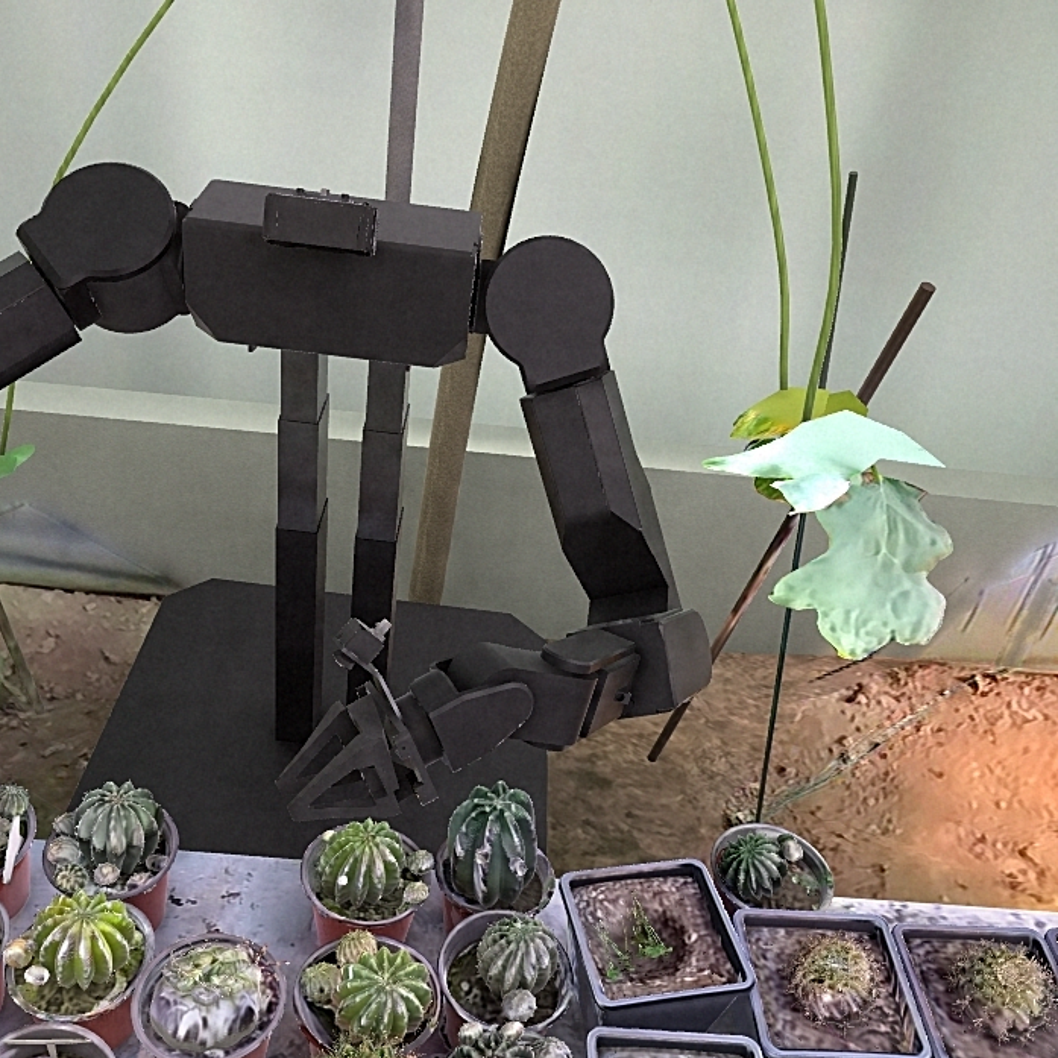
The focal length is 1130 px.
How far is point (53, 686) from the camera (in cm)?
191.0
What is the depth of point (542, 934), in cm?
93.6
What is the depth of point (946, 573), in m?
2.074
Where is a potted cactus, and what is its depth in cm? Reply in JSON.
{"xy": [181, 1011], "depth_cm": 86.4}
